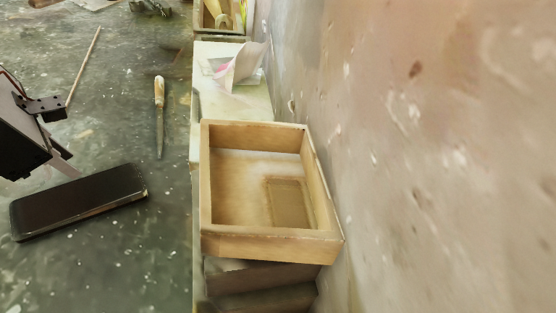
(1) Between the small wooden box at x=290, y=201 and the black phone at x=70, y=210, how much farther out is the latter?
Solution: The black phone at x=70, y=210 sits 16.2 centimetres further back.
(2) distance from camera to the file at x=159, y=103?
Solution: That's 62.2 centimetres.
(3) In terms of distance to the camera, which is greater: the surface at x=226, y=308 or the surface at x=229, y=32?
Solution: Farther: the surface at x=229, y=32
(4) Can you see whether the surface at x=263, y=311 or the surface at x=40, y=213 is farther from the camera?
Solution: The more distant is the surface at x=40, y=213.
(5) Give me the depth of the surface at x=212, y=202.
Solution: The depth is 27.5 centimetres.
